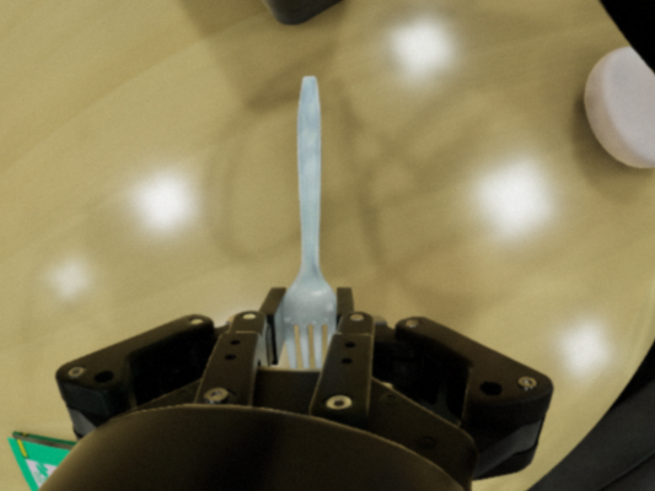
**Determine whether the utensil located at (310, 297) is positioned at a distance of less than 7 centimeters from the camera. Yes or no?**
no

**distance from pixel (10, 235) to the utensil located at (310, 297)? Report lengths in cm.**
28.9

**Depth to pixel (73, 347), please. Report lengths in cm.**
25.1

**Estimate the distance from the camera to pixel (490, 124). Report lengths in cm.**
20.4

**How much further from the camera does pixel (10, 235) appear to be than pixel (554, 88)? Report lengths in cm.**
5.9

